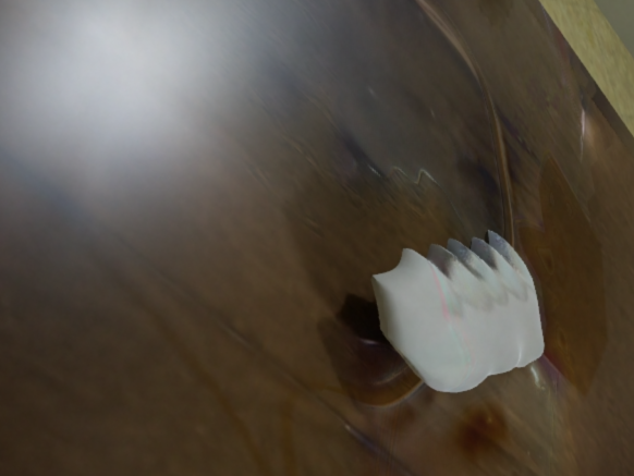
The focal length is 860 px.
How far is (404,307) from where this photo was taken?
572 millimetres

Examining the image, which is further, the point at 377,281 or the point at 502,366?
the point at 502,366

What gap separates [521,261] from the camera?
0.706 meters

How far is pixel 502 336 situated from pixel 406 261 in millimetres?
106

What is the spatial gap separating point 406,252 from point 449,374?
0.088 m

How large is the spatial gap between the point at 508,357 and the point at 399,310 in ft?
0.398

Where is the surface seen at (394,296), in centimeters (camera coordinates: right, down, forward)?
(5.2, 3.9, 56.9)

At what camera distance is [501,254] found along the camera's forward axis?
2.283ft

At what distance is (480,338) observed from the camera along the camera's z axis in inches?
24.23

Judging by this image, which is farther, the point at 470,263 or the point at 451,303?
the point at 470,263

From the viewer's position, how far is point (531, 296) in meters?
0.692

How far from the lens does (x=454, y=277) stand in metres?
0.622

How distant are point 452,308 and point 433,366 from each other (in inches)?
1.75

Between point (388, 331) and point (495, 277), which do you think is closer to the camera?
point (388, 331)

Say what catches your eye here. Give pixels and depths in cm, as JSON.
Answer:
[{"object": "white ridged block", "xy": [422, 314], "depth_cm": 58.0}]

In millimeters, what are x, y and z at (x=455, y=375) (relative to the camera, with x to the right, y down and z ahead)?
(96, 95, 597)

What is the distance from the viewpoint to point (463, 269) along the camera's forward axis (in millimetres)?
633

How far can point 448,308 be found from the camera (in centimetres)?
59.8
